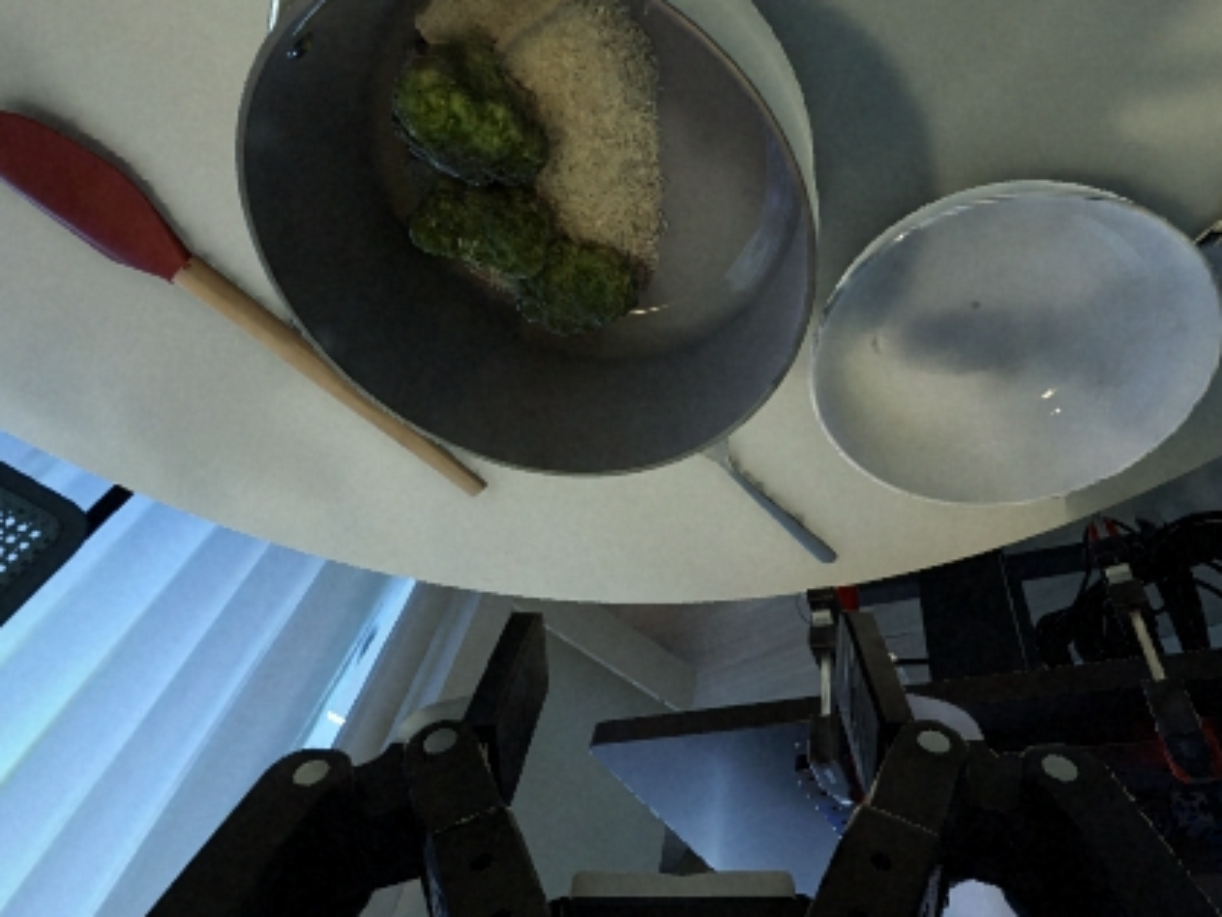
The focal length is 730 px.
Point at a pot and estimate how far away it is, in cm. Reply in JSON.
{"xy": [462, 387], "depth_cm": 33.5}
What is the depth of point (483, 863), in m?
0.098
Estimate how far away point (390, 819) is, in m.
0.116
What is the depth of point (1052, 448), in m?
0.392
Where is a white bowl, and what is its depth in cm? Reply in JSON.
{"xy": [1049, 396], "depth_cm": 39.2}
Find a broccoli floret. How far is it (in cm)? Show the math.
Location: (552, 297)
Edges: (545, 325), (616, 249)
Span in the image = √((616 - 545)² + (325 - 249)²) = 104 px
Actual span ≈ 5.0 cm
Depth = focal length × actual span / span in the image = 730 × 5.0 / 104 = 35.1 cm
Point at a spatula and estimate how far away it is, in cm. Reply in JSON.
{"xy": [44, 172], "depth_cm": 37.2}
